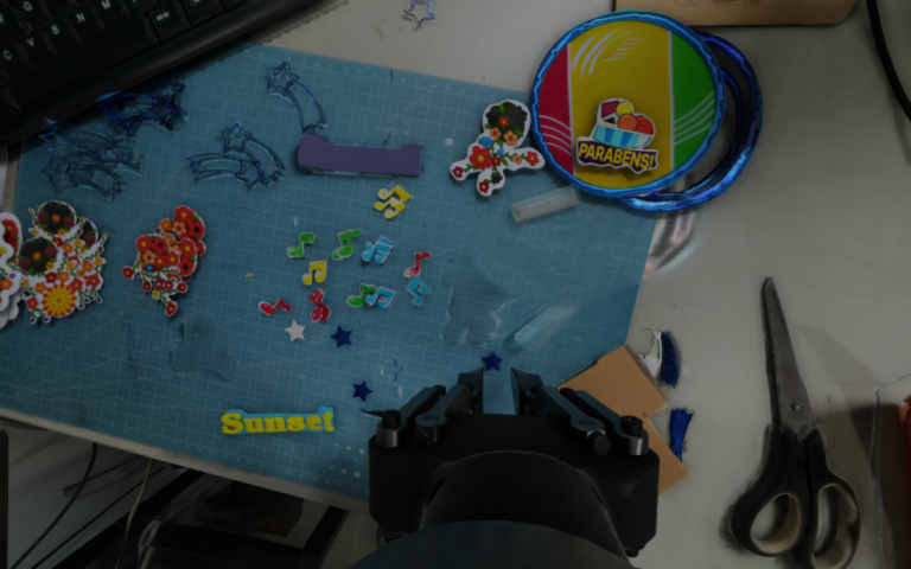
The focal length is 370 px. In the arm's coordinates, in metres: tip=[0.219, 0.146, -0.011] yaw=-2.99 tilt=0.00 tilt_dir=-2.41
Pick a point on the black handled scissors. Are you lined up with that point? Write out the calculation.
Black handled scissors: at (787, 462)
Spot straight below the gripper: (496, 366)
Error right in the picture ≈ 0.182 m
Error up in the picture ≈ -0.057 m
Picture right, in the arm's axes = (cos(yaw), sin(yaw)) = (cos(-2.99), sin(-2.99)) = (-0.989, -0.151)
Picture up, in the arm's axes = (-sin(yaw), cos(yaw)) = (0.151, -0.989)
Move = error right × picture right + error up × picture up = 0.182 × (-0.989, -0.151) + (-0.057) × (0.151, -0.989) = (-0.189, 0.029) m
Target = tip + move = (0.219, 0.146) + (-0.189, 0.029) = (0.030, 0.175) m
Distance to move = √((-0.189)² + 0.029²) = 0.191 m
Lined up (within 0.02 m)? 0.191 ≥ 0.02, so no
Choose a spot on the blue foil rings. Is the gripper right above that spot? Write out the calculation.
Blue foil rings: at (661, 208)
Spot straight below the gripper: (496, 366)
Error right in the picture ≈ 0.103 m
Error up in the picture ≈ 0.105 m
Picture right, in the arm's axes = (cos(yaw), sin(yaw)) = (cos(-2.99), sin(-2.99)) = (-0.989, -0.151)
Picture up, in the arm's axes = (-sin(yaw), cos(yaw)) = (0.151, -0.989)
Move = error right × picture right + error up × picture up = 0.103 × (-0.989, -0.151) + 0.105 × (0.151, -0.989) = (-0.086, -0.119) m
Target = tip + move = (0.219, 0.146) + (-0.086, -0.119) = (0.133, 0.027) m
Distance to move = √((-0.086)² + (-0.119)²) = 0.147 m
Lined up (within 0.02 m)? 0.147 ≥ 0.02, so no
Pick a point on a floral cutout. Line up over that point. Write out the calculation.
Floral cutout: at (51, 217)
Spot straight below the gripper: (496, 366)
Error right in the picture ≈ -0.318 m
Error up in the picture ≈ 0.104 m
Picture right, in the arm's axes = (cos(yaw), sin(yaw)) = (cos(-2.99), sin(-2.99)) = (-0.989, -0.151)
Picture up, in the arm's axes = (-sin(yaw), cos(yaw)) = (0.151, -0.989)
Move = error right × picture right + error up × picture up = -0.318 × (-0.989, -0.151) + 0.104 × (0.151, -0.989) = (0.330, -0.055) m
Target = tip + move = (0.219, 0.146) + (0.330, -0.055) = (0.549, 0.091) m
Distance to move = √(0.330² + (-0.055)²) = 0.335 m
Lined up before moving (within 0.02 m)? 0.335 ≥ 0.02, so no
